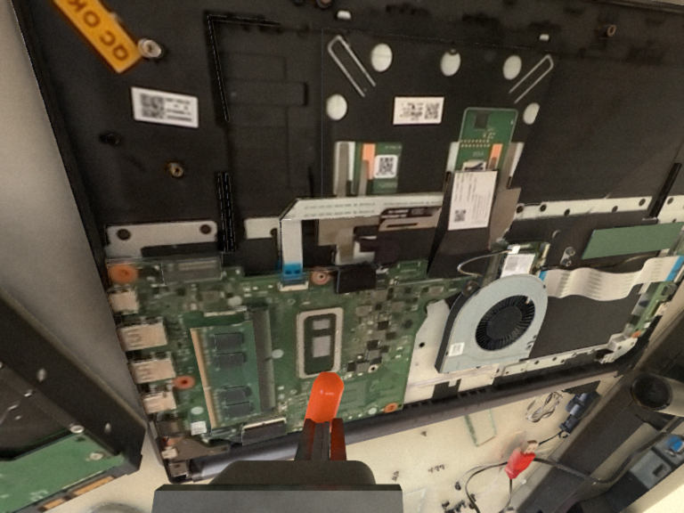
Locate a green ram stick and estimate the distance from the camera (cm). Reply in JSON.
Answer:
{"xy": [220, 385], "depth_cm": 16.9}

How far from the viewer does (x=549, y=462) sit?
33.6 cm

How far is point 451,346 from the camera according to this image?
20.5 cm

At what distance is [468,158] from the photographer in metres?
0.16

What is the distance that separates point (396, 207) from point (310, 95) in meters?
0.06

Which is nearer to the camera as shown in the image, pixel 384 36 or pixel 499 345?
pixel 384 36

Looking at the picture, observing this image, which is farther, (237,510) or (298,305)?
(298,305)

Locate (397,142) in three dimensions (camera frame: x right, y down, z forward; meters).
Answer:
(0.024, -0.049, 0.143)

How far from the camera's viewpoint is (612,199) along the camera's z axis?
0.20m

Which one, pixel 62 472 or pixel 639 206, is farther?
pixel 639 206

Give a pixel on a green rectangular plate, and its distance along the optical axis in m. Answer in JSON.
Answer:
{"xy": [641, 235], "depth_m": 0.215}

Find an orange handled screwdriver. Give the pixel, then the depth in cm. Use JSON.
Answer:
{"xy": [331, 385], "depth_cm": 12.1}

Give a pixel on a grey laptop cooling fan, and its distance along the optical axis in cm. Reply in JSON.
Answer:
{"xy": [499, 337], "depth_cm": 21.6}

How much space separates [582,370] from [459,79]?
258mm

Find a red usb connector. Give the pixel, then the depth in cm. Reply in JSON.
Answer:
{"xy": [512, 468], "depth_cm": 31.9}

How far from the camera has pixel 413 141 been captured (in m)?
0.14

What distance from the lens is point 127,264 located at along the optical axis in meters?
0.13

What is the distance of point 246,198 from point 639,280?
10.53 inches

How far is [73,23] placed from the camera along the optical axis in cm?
10.0

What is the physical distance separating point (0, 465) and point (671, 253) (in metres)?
0.40

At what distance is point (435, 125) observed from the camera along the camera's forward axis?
5.68 inches

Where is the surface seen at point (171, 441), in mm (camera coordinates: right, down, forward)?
(-91, 99, 178)
